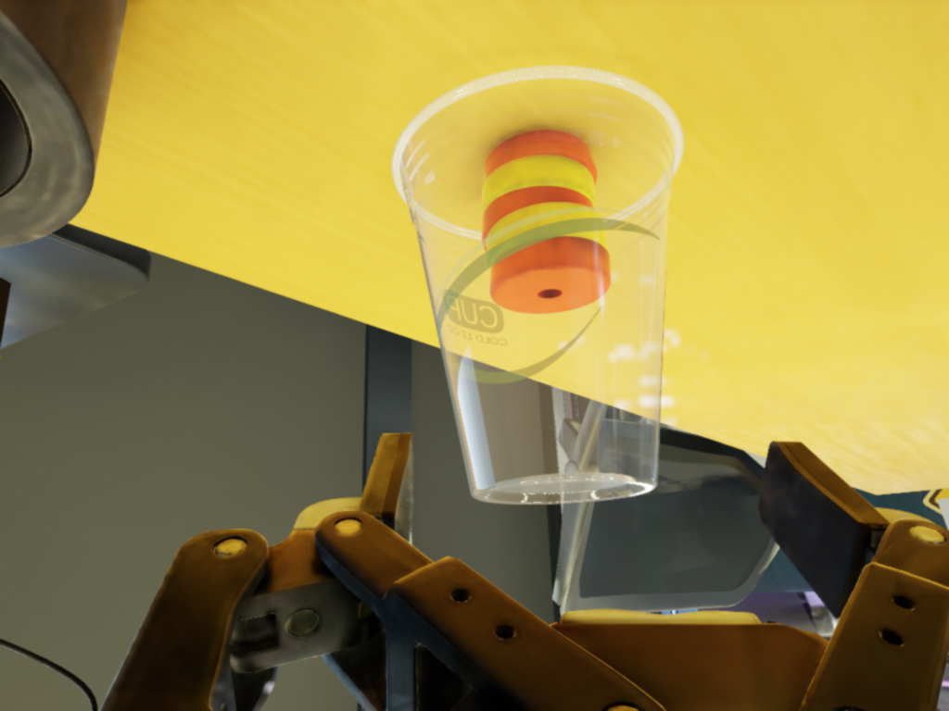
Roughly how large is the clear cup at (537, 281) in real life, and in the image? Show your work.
Real size ≈ 12.6 cm
Edge pixels: (537, 65), (537, 504)
Apparent size = 504 − 65 = 439 px
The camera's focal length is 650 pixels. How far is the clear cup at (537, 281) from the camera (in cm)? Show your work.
Distance = focal length × real size ÷ apparent size = 650 × 12.6 ÷ 439 = 18.7 cm
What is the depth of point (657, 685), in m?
0.08
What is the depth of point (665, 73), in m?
0.18
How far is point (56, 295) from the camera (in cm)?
41.8
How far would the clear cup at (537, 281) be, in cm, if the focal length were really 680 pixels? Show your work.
Distance = focal length × real size ÷ apparent size = 680 × 12.6 ÷ 439 = 19.5 cm
